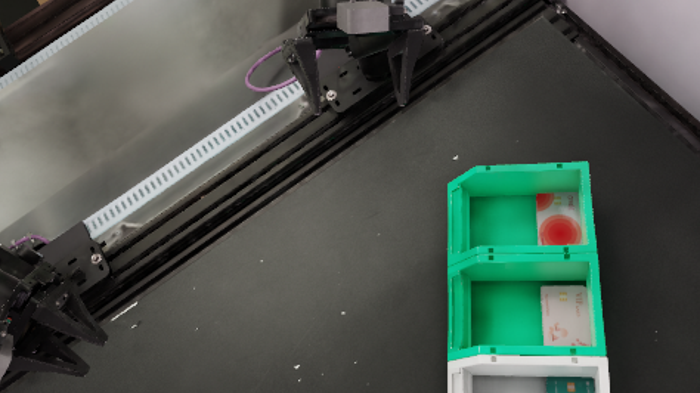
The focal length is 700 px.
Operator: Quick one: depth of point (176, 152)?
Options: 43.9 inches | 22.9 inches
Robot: 43.9 inches
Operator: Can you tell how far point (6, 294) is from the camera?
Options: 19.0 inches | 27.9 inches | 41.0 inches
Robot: 27.9 inches
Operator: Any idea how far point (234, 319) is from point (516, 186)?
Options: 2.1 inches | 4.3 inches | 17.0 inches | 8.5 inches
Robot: 17.0 inches
